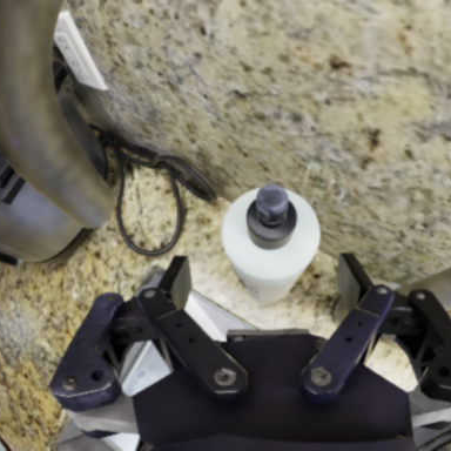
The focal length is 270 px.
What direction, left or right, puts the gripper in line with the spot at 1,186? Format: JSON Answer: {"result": "left"}
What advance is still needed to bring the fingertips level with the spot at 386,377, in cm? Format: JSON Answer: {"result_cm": 4}
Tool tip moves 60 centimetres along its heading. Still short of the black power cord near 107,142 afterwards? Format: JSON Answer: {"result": false}
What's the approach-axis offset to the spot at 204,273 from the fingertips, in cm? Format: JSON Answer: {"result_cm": 14}
